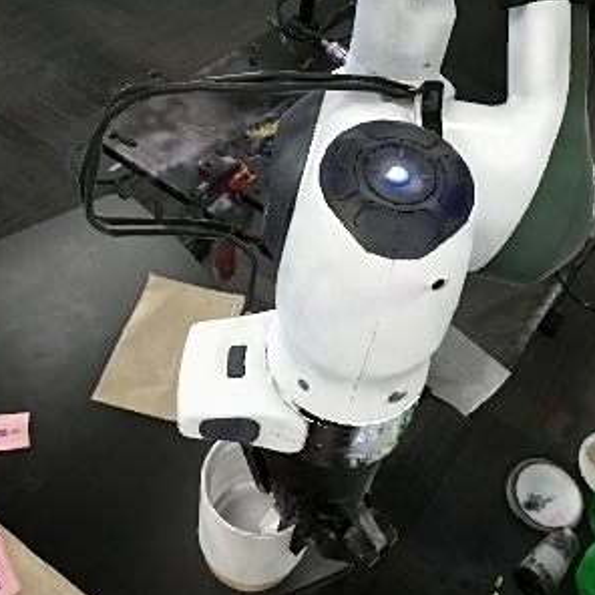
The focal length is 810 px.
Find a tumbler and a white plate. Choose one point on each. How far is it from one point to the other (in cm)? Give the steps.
Tumbler: at (559, 549), depth ≈ 171.4 cm
White plate: at (539, 501), depth ≈ 186.1 cm
Difference in the image plane ≈ 4.9 cm
Depth difference = 186.1 − 171.4 = 14.7 cm
Total distance = √(difference in the image plane² + depth difference²) = √(4.9² + 14.7²) = 15.5 cm
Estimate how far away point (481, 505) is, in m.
1.836
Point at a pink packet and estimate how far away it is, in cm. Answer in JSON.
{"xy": [5, 427], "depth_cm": 72.3}
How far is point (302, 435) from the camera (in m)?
0.415
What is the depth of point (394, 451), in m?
1.899
